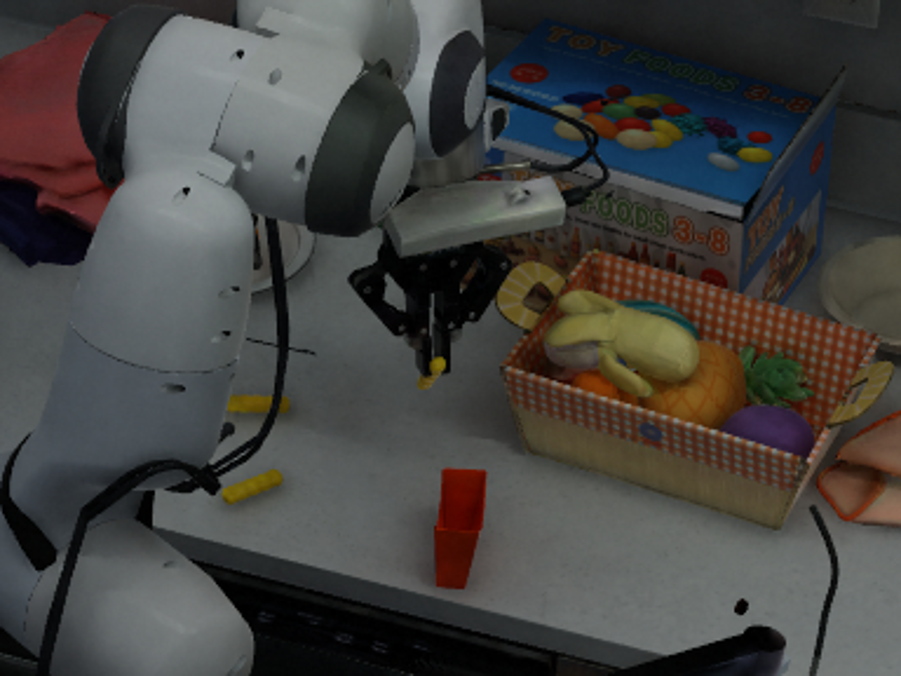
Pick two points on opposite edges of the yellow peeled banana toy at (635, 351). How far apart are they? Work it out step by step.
Physical size ≈ 11.6 cm
Opposite edges: (558, 321), (692, 373)
Size in pixels = √((692 − 558)² + (373 − 321)²) = 144 px
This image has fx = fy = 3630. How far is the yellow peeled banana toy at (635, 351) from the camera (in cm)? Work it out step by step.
Distance = focal length × physical size ÷ size in pixels = 3630 × 11.6 ÷ 144 = 292.4 cm
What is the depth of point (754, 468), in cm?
288.0
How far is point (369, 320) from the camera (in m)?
3.138
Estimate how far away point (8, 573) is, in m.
2.327
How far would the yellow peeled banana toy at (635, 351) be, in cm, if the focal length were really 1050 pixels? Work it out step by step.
Distance = focal length × physical size ÷ size in pixels = 1050 × 11.6 ÷ 144 = 84.6 cm
